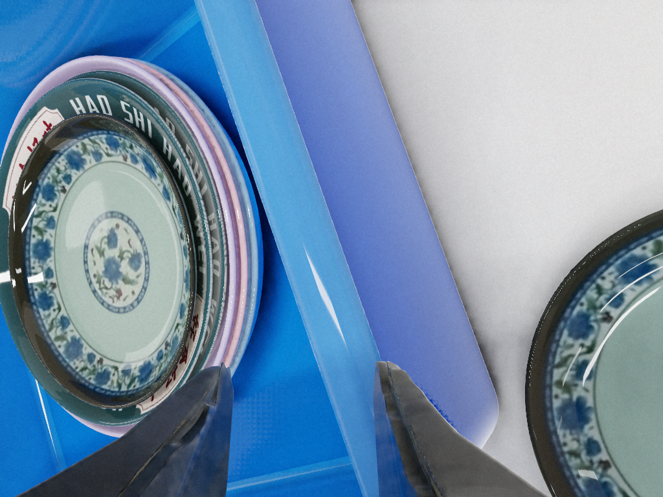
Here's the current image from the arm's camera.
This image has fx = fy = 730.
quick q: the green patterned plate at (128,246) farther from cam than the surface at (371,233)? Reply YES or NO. YES
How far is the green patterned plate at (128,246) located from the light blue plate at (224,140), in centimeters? 8.3 centimeters
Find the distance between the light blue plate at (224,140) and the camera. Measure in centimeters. 33.9 centimeters
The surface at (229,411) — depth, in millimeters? 145 millimeters
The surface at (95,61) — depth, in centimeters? 36.9 centimeters
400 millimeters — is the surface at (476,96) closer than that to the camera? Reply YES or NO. YES
